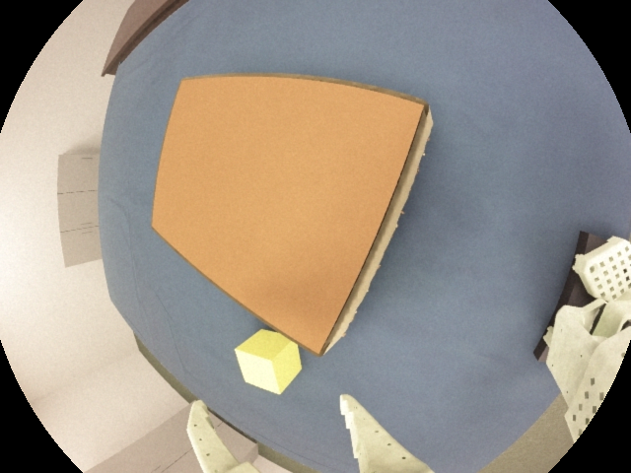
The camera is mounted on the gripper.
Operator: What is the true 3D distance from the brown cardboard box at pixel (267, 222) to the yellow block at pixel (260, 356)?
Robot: That's roughly 110 mm.
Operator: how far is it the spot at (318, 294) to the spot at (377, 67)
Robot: My estimate is 160 mm.
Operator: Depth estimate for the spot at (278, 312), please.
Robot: Roughly 146 mm from the viewpoint.
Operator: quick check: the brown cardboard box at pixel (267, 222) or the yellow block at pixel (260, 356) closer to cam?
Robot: The nearer one is the brown cardboard box.
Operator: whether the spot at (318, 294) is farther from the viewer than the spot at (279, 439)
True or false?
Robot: False.
